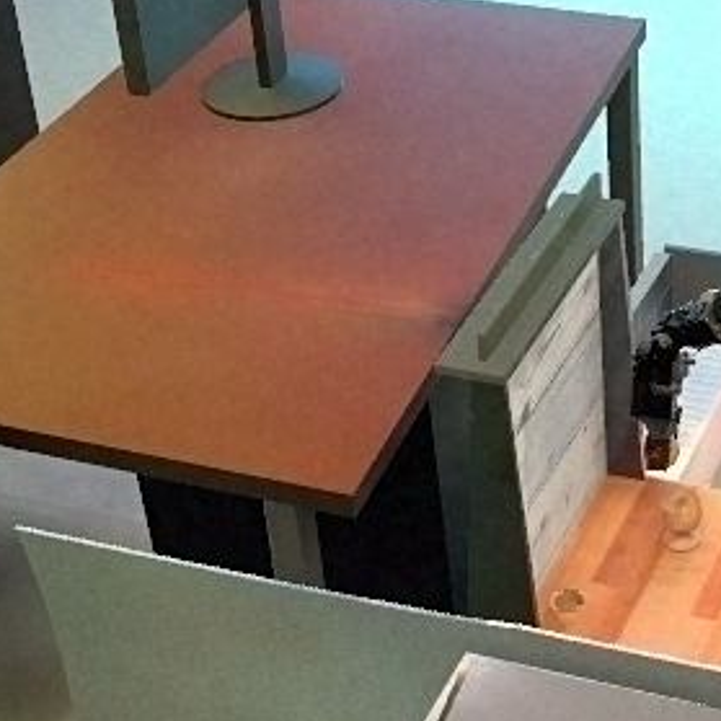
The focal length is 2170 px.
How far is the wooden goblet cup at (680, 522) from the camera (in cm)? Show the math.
Actual size ≈ 7.0 cm
Opposite edges: (680, 489), (680, 552)
Apparent size = 552 - 489 = 63 px
Distance = focal length * actual size / apparent size = 2170 * 7.0 / 63 = 241.1 cm
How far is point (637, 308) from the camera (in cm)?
266.5
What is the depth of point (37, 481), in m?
3.507
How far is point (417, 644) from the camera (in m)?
2.120
